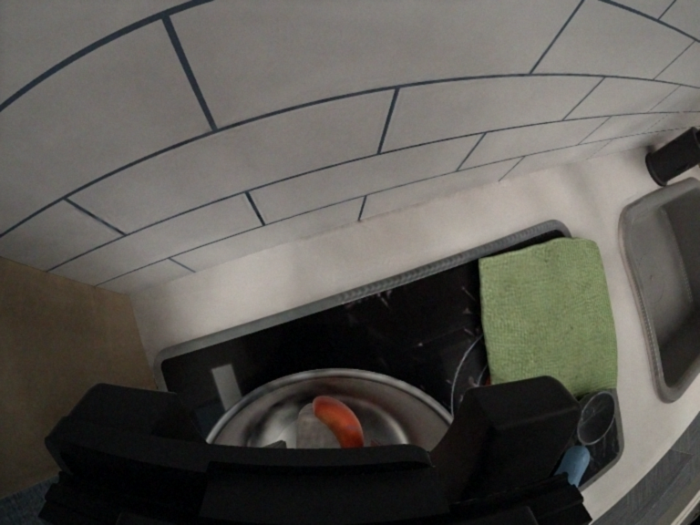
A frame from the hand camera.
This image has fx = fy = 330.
Gripper vs the point at (668,93) in the camera picture: move up or move down to point straight at it?

up

Given the wrist camera frame, should the end effector be moved up or down to point directly at the point at (420,300)?

up

to reach the point at (635,329) do the jaws go right?

yes

How much does the wrist need to advance for the fingertips to be even with the point at (420,300)?

5.0 cm

